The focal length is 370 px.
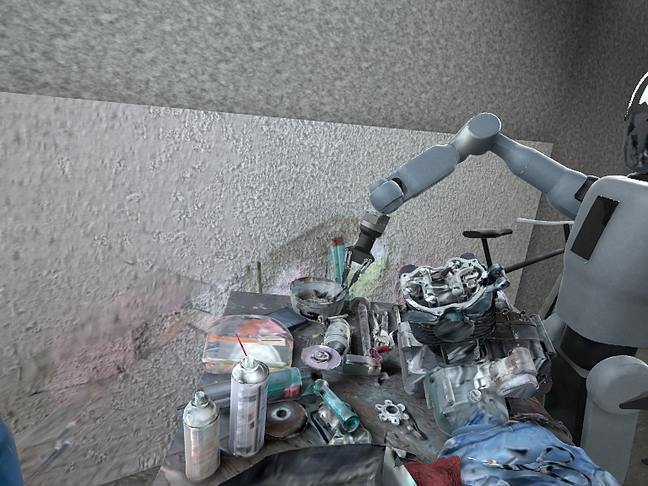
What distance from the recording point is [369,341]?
1016 millimetres

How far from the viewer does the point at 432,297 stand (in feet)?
2.169

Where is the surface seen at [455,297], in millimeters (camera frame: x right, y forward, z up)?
(238, 667, -99)

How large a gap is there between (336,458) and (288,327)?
1.532ft

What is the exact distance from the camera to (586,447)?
3.079 feet

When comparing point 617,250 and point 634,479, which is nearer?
point 617,250

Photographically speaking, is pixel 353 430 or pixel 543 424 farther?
pixel 543 424

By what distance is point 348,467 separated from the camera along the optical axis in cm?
62.5

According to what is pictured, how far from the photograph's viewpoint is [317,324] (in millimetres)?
1127

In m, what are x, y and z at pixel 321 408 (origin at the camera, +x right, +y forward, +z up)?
(-0.005, 0.788, -0.356)

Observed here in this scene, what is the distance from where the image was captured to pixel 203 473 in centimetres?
60.4

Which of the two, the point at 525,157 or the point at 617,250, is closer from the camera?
the point at 617,250

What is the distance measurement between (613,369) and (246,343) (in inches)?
34.10

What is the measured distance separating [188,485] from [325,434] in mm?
262

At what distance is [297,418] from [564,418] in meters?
0.760

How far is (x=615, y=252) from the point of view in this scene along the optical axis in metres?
0.793

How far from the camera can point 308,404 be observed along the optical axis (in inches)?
31.85
